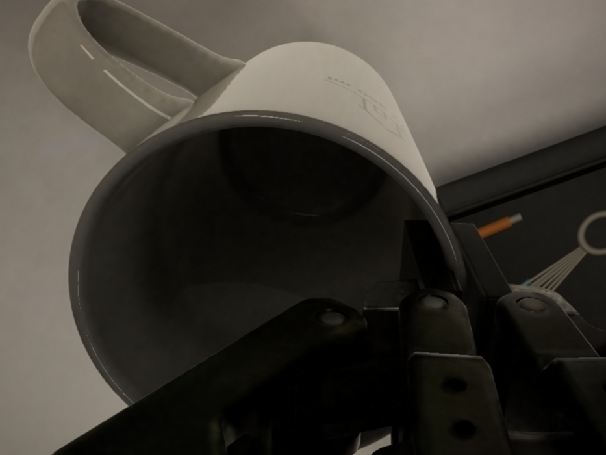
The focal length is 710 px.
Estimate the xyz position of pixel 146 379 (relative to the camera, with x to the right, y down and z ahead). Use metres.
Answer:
(-0.037, 0.036, 0.168)

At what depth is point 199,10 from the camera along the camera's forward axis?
11.79 inches

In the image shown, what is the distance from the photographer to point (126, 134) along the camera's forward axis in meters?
0.162

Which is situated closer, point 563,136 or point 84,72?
point 84,72

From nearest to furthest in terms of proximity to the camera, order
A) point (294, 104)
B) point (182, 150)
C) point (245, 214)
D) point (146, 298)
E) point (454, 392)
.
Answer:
point (454, 392) → point (294, 104) → point (146, 298) → point (182, 150) → point (245, 214)

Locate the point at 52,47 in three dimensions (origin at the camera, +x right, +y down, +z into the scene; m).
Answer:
(-0.055, -0.040, 0.155)

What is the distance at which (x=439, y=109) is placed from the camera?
0.316 meters

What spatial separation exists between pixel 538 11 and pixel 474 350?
22.7 cm

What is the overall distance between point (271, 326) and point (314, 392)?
0.014m

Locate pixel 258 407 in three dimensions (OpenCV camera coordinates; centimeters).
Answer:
(-0.7, 2.6, 10.4)

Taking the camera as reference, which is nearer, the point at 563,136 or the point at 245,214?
the point at 245,214

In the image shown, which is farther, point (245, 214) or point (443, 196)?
point (443, 196)

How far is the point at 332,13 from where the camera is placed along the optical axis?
29.9cm

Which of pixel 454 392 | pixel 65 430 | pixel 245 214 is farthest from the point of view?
pixel 65 430

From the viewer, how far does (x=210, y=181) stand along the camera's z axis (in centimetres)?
24.5

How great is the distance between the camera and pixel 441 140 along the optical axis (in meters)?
0.322

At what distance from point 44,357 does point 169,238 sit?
0.206 metres

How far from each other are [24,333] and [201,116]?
27.5cm

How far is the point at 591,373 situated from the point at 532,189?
211 millimetres

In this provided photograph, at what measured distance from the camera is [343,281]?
0.225 metres

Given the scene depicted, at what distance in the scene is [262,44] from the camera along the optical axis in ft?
1.001

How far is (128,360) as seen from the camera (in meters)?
0.166
